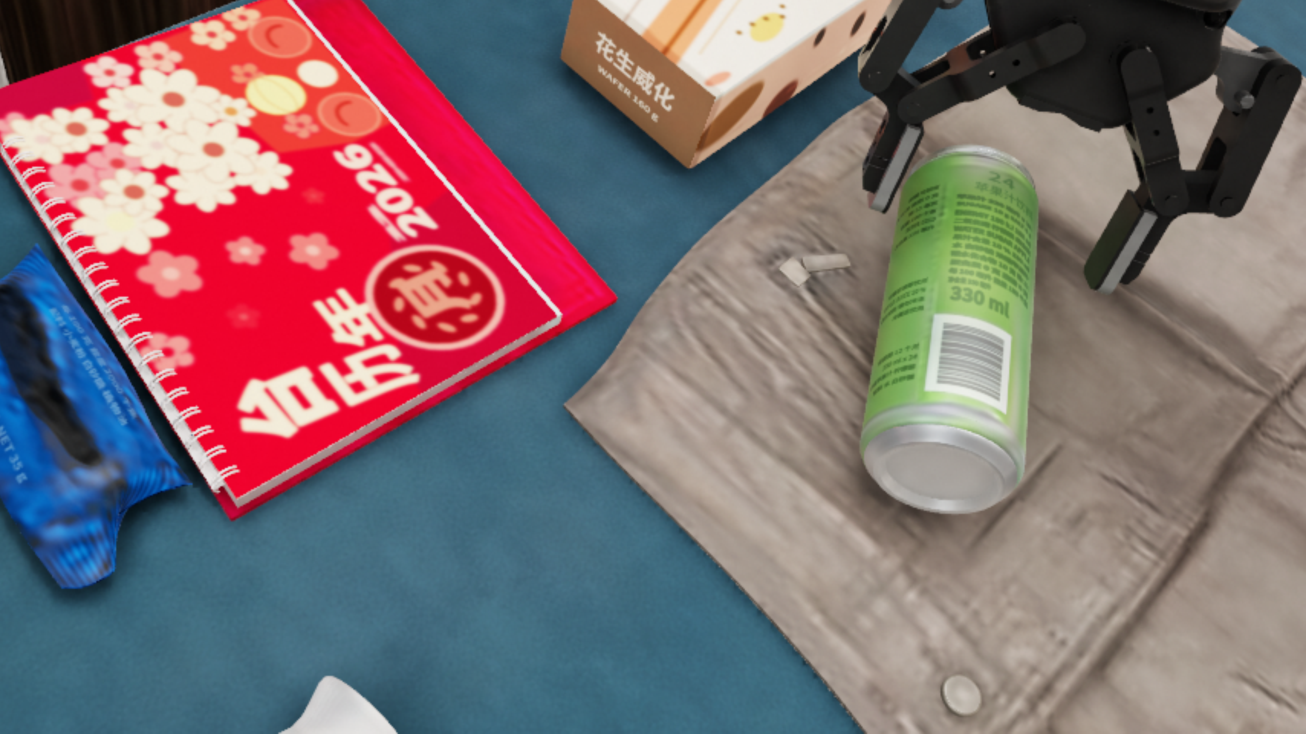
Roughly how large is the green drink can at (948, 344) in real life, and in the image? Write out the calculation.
True size ≈ 15.2 cm
Edge pixels: (939, 513), (959, 145)
Size in pixels = √((959 − 939)² + (513 − 145)²) = 369 px
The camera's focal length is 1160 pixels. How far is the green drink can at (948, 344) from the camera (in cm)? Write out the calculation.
Distance from the camera = focal length × true size / size in pixels = 1160 × 15.2 / 369 = 47.8 cm
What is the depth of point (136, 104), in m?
0.477
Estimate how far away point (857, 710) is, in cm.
38.5
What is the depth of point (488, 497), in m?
0.411
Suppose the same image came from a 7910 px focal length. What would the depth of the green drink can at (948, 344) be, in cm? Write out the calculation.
Distance from the camera = focal length × true size / size in pixels = 7910 × 15.2 / 369 = 325.8 cm
